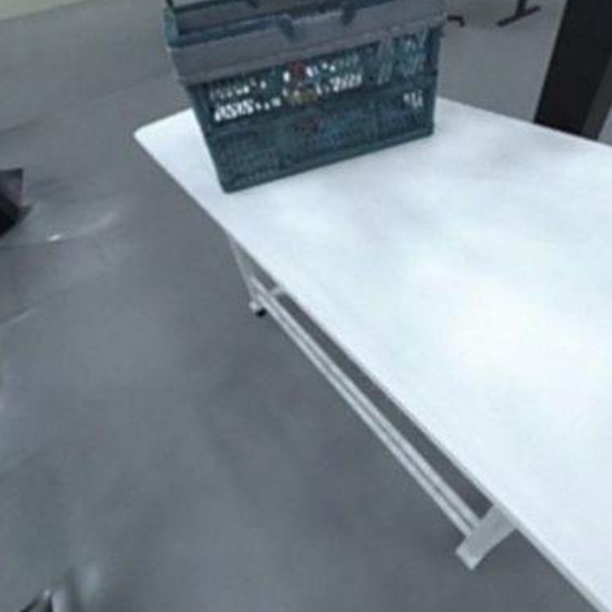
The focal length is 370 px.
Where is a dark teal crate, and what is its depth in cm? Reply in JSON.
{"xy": [208, 49], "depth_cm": 51.3}
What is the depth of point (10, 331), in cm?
157.1
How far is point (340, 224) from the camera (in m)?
0.57
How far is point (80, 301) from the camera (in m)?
1.64
